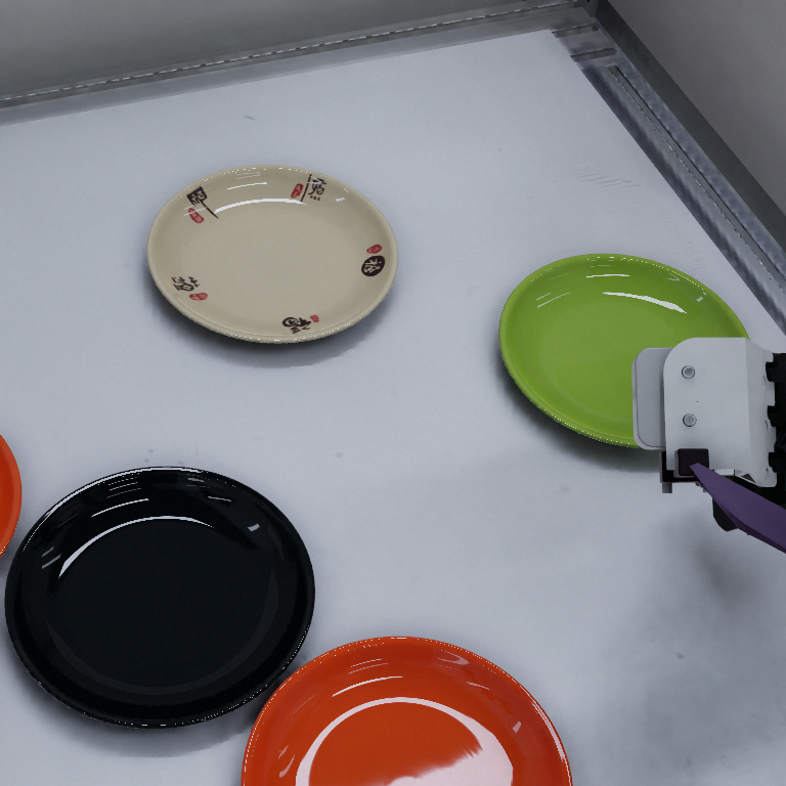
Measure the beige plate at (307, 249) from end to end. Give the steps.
Real size ~ 15.0 cm
Opposite edges: (146, 253), (398, 253)
Size in pixels = 398 - 146 = 252 px
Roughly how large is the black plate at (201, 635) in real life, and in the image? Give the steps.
Real size ~ 15.1 cm
Opposite edges: (4, 597), (314, 597)
Size in pixels = 314 - 4 = 310 px
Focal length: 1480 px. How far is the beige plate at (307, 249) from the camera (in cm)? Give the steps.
Depth = focal length * real size / size in pixels = 1480 * 15.0 / 252 = 88.1 cm
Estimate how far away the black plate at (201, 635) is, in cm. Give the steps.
Depth = focal length * real size / size in pixels = 1480 * 15.1 / 310 = 72.1 cm
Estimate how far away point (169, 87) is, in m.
1.02
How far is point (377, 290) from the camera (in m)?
0.88
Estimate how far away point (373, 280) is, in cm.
88.8
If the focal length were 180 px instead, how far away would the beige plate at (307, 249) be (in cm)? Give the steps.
Depth = focal length * real size / size in pixels = 180 * 15.0 / 252 = 10.7 cm
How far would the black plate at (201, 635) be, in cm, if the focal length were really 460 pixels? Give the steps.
Depth = focal length * real size / size in pixels = 460 * 15.1 / 310 = 22.4 cm
